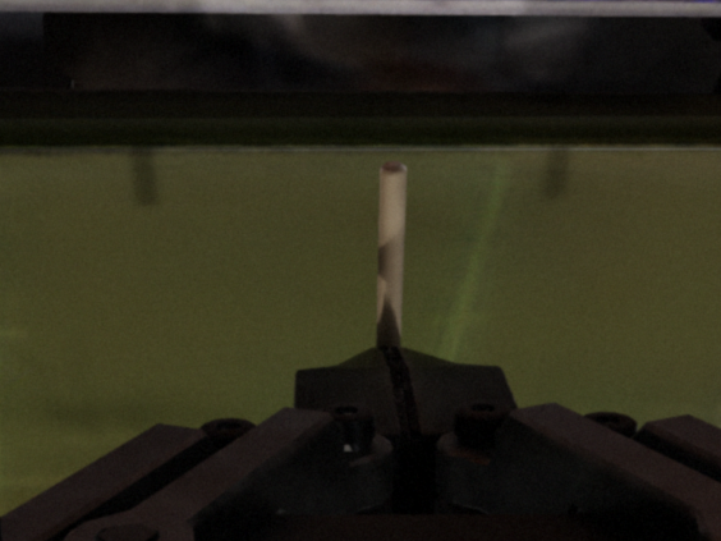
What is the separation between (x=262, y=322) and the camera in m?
0.33

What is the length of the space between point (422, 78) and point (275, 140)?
0.64 m

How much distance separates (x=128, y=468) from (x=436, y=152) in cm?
17.2

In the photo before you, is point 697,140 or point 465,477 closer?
point 465,477

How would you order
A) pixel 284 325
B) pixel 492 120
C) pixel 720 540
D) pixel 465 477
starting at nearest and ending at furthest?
1. pixel 720 540
2. pixel 465 477
3. pixel 492 120
4. pixel 284 325

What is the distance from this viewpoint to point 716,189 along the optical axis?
32.6 cm

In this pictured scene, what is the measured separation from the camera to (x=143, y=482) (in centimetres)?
13.8

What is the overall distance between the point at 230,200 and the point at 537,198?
0.06m

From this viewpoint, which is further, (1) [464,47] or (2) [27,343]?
(1) [464,47]

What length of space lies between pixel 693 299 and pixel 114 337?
0.13 metres

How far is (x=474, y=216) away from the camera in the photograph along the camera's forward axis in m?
0.32

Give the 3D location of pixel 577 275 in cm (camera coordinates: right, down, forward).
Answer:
(4.7, 0.1, 33.7)

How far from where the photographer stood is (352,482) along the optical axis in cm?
16.0

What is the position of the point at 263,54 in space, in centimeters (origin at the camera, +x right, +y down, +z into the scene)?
(-5.8, -13.0, 92.4)

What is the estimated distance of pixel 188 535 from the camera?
0.12 m

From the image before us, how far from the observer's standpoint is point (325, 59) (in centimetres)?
92.3

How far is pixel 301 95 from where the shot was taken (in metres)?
0.31

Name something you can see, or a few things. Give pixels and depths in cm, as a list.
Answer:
- small stick [386, 265]: 21.3 cm
